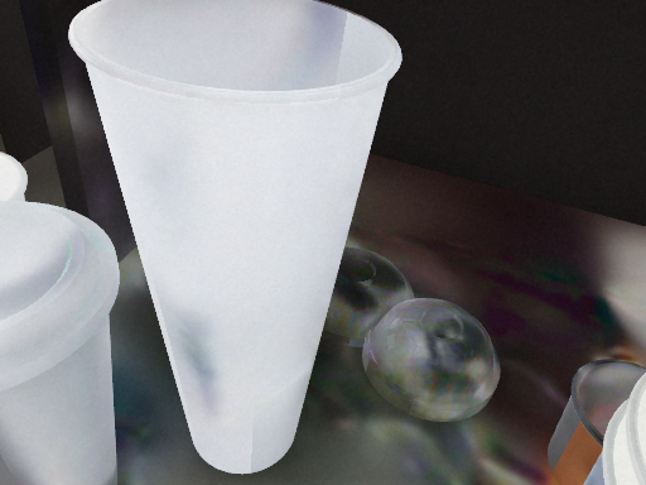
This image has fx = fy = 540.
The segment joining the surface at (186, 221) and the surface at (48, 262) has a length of 60 mm.
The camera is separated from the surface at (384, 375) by 335 mm.
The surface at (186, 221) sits 163 mm from the camera.
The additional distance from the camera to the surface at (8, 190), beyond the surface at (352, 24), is 115 mm.
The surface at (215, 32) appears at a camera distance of 210 mm.
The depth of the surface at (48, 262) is 186 mm.
